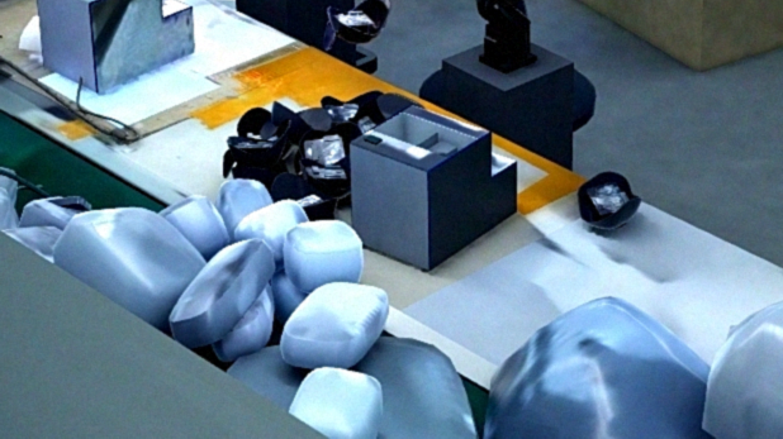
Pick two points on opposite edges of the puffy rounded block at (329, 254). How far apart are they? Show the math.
Actual size ≈ 9.6 cm
Edge pixels: (283, 259), (362, 252)
Size in the image = sqrt((362 - 283)^2 + (259 - 252)^2) = 79 px
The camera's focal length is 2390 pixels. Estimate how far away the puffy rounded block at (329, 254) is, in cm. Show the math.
Distance = focal length * actual size / size in the image = 2390 * 9.6 / 79 = 290.4 cm
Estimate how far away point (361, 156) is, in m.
3.030
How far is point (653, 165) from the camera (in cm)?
485.5
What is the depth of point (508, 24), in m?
3.497
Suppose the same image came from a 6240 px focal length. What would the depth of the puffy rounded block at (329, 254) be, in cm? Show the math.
Distance = focal length * actual size / size in the image = 6240 * 9.6 / 79 = 758.3 cm
